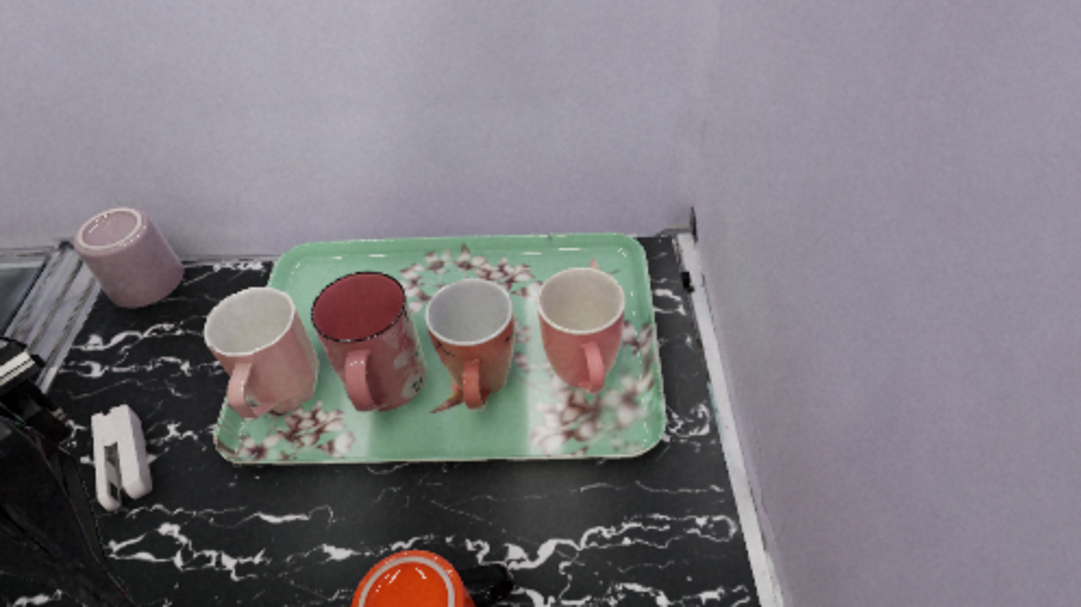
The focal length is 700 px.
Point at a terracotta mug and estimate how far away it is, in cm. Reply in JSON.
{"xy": [466, 344], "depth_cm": 62.0}
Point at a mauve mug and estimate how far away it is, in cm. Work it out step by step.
Pixel: (142, 253)
Opposite edges: (98, 213), (159, 300)
Apparent size = √((159 − 98)² + (300 − 213)²) = 106 px
Physical size ≈ 11.6 cm
Depth = focal length × physical size / apparent size = 700 × 11.6 / 106 = 76.6 cm
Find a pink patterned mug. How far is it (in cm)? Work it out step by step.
Pixel: (351, 318)
Opposite edges: (344, 276), (402, 404)
Apparent size = √((402 − 344)² + (404 − 276)²) = 141 px
Physical size ≈ 13.7 cm
Depth = focal length × physical size / apparent size = 700 × 13.7 / 141 = 68.0 cm
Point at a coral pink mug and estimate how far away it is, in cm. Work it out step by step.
Pixel: (594, 325)
Opposite edges: (580, 268), (580, 386)
Apparent size = 386 − 268 = 118 px
Physical size ≈ 11.7 cm
Depth = focal length × physical size / apparent size = 700 × 11.7 / 118 = 69.4 cm
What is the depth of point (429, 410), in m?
0.702
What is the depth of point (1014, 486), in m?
0.279
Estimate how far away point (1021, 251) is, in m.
0.265
